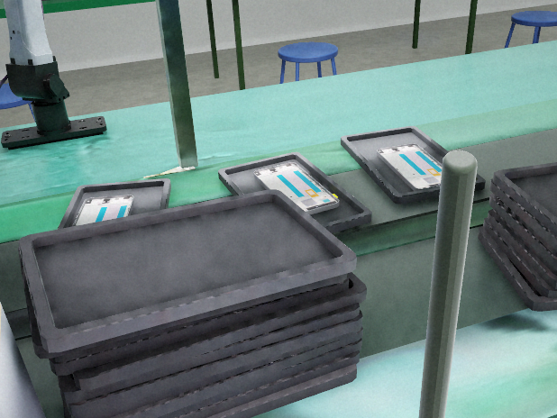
<question>If I'm looking through this camera, how far away is the spot at (168, 17), in millimetres?</question>
<answer>883 millimeters</answer>
<question>For this image, is the black tray at (140, 345) less than 1000 millimeters away from the camera? Answer yes or no.</question>
<answer>Yes</answer>
<question>Okay, how far behind the spot at (202, 343) does the spot at (525, 65) sit, in millimetres?</question>
<answer>953 millimeters</answer>
<question>How far is the spot at (108, 413) from where the picture was taken, in millimetres?</question>
<answer>470 millimeters</answer>
<question>what depth is the spot at (98, 379) at
In millimetres, please.</question>
<answer>449 millimeters</answer>
<question>Report the depth value at the spot at (442, 208). In millimetres, please.</question>
<answer>311 millimeters</answer>
<question>From this vantage point, how far off is the spot at (251, 403), in millimetres?</question>
<answer>527 millimeters</answer>
